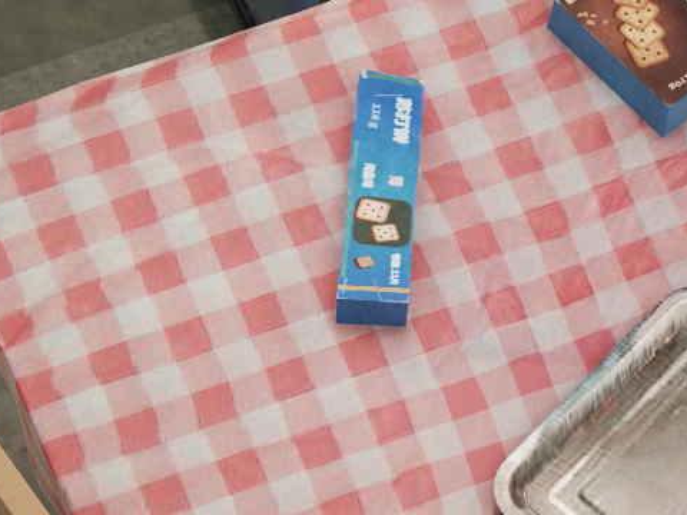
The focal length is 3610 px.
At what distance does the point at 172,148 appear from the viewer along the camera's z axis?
290.6 cm

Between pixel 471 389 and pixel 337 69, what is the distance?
0.309 m

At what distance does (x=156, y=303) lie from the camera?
2.838m

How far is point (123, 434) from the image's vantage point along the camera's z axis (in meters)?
2.783

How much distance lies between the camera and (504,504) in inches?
107.91

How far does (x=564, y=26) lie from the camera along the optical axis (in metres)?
2.936

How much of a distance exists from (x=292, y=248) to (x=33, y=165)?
0.724 feet

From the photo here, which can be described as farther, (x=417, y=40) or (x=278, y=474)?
(x=417, y=40)

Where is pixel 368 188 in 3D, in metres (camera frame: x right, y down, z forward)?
(0.020, -0.055, 2.841)

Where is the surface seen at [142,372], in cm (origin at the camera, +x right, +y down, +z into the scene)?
(-15.6, 9.0, 280.9)

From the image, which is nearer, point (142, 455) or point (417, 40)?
point (142, 455)

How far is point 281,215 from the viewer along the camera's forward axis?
287.9 centimetres

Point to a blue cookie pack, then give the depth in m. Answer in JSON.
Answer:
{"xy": [397, 116], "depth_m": 2.874}

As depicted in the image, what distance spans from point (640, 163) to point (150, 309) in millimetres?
414

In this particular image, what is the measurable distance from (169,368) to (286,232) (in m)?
0.152

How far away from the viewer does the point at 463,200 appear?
288.9cm

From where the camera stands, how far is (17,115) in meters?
2.917
